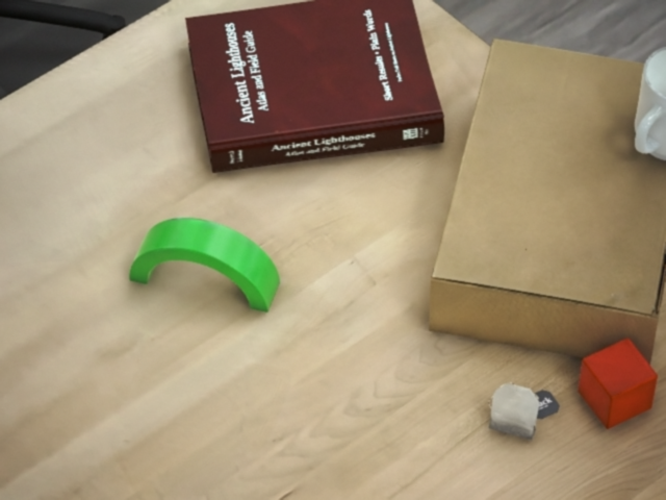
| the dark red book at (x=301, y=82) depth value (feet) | 7.3 |
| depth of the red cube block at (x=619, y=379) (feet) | 6.4 |
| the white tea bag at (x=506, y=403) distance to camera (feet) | 6.4 |
